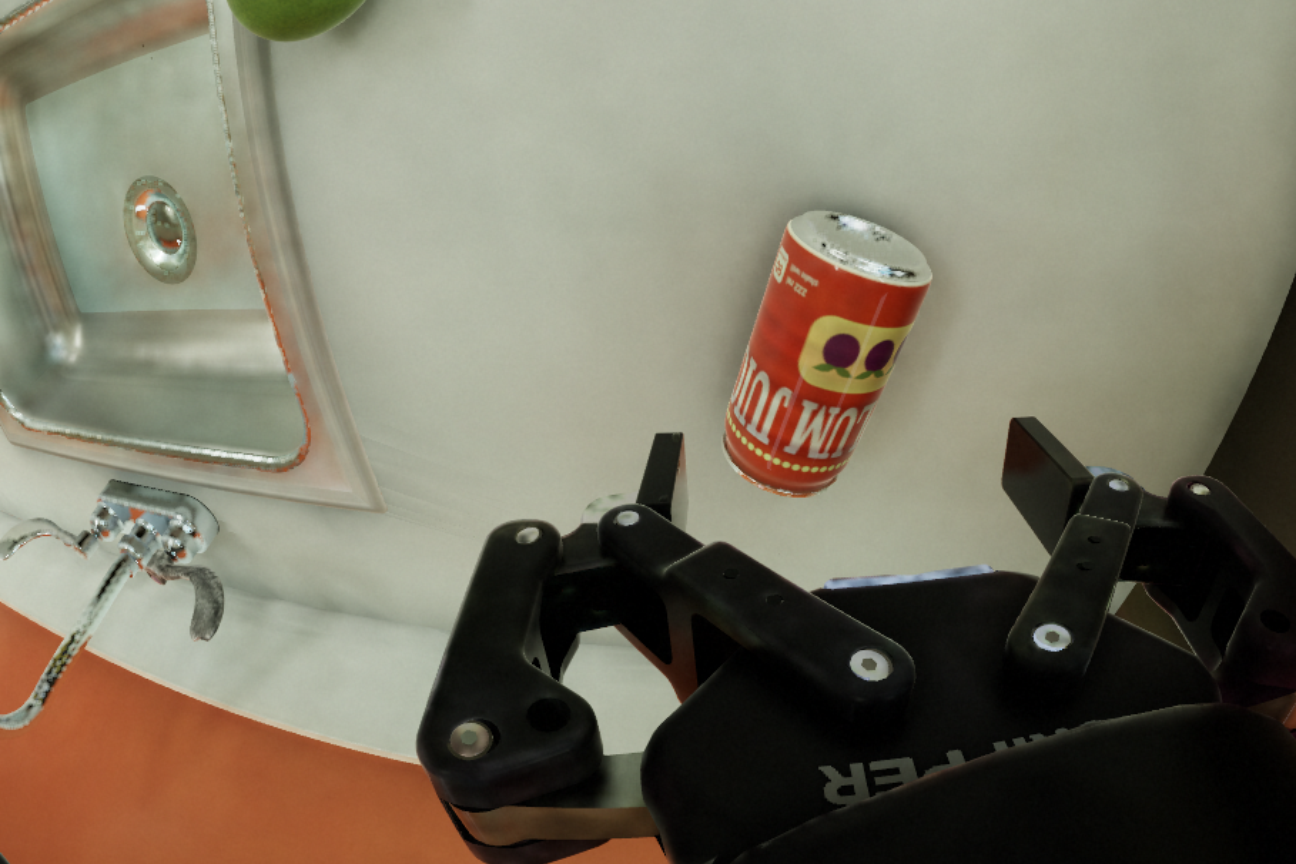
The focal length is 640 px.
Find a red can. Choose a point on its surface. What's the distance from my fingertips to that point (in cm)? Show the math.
Where the fingertips would meet: pixel (841, 436), depth ~ 17.2 cm
Red can: pixel (789, 381), depth ~ 22.6 cm
Ahead = object depth - fingertip depth = 22.6 - 17.2 = 5.4 cm
Right of the fingertips ~ -1.0 cm
Down from the fingertips ~ -1.3 cm
Straight-line distance = sqrt(ahead**2 + right**2 + down**2) = sqrt(5.4**2 + (-1.0)**2 + (-1.3)**2) = 5.6 cm
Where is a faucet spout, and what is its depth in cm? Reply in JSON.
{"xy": [83, 635], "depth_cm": 23.7}
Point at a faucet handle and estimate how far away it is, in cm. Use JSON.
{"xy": [163, 568], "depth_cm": 29.1}
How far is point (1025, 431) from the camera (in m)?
0.146
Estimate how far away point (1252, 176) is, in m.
0.231
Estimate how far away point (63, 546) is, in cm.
37.4
